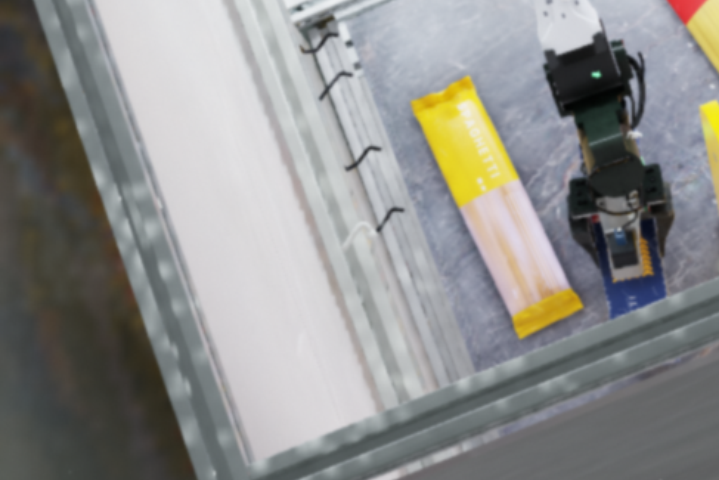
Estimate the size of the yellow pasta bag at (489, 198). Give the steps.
Real size ~ 30.4 cm
Opposite edges: (437, 93), (552, 323)
Size in the image = sqrt((552 - 437)**2 + (323 - 93)**2) = 257 px
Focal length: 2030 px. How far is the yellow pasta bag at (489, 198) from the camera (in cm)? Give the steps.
Depth = focal length * real size / size in the image = 2030 * 30.4 / 257 = 240.1 cm
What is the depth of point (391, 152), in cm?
241.8
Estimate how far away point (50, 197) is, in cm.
161.8
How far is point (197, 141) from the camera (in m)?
1.54
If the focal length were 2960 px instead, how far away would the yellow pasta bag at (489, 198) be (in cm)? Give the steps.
Depth = focal length * real size / size in the image = 2960 * 30.4 / 257 = 350.1 cm
